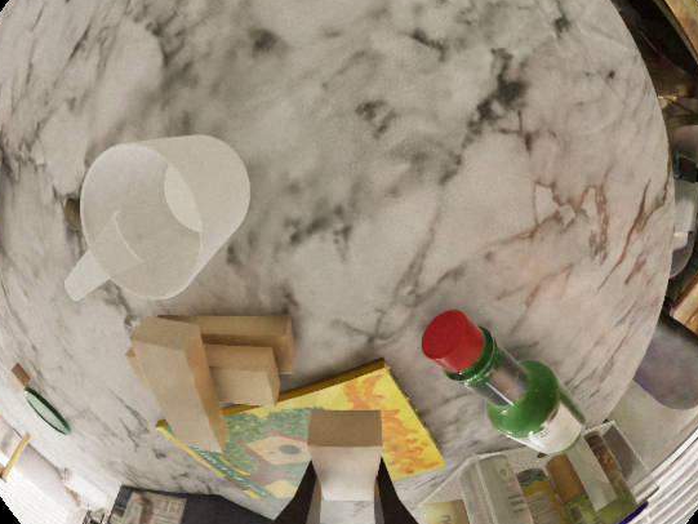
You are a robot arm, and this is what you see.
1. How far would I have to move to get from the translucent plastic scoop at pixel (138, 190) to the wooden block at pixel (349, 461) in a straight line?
12.8 cm
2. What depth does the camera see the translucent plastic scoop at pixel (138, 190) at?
9.2 cm
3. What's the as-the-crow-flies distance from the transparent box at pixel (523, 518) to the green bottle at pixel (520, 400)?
14.5 cm
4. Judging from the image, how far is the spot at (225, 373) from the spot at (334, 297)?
5.9 cm
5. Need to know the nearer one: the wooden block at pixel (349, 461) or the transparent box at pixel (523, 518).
The wooden block
